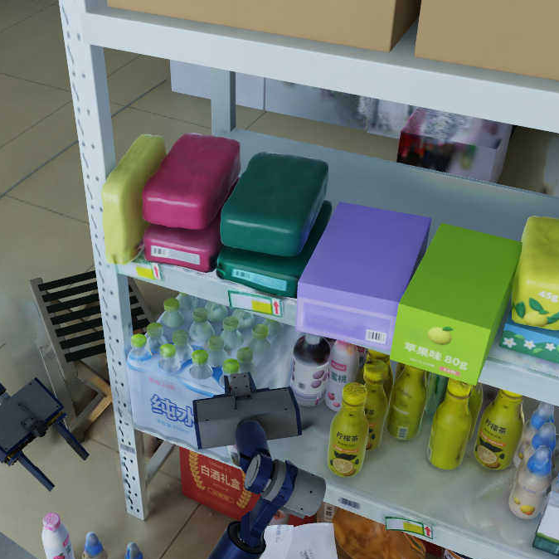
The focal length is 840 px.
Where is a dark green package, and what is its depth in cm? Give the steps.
Location: (272, 199)
Opposite edges: (230, 195), (319, 210)
Size in pixels = √((319 - 230)² + (210 - 195)²) = 90 px
True size ≈ 15.1 cm
Depth = focal length · true size / size in pixels = 840 · 15.1 / 90 = 140.9 cm
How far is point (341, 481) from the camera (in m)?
1.600
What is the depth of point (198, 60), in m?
1.159
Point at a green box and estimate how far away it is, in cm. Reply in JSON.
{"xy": [463, 308], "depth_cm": 116.0}
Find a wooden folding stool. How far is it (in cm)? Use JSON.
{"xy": [69, 370], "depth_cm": 195.2}
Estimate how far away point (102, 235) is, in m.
1.466
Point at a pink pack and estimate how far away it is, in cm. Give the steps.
Location: (174, 192)
Opposite edges: (161, 163), (225, 199)
Size in pixels = √((225 - 161)² + (199 - 163)²) = 73 px
True size ≈ 12.7 cm
Depth = focal length · true size / size in pixels = 840 · 12.7 / 73 = 146.1 cm
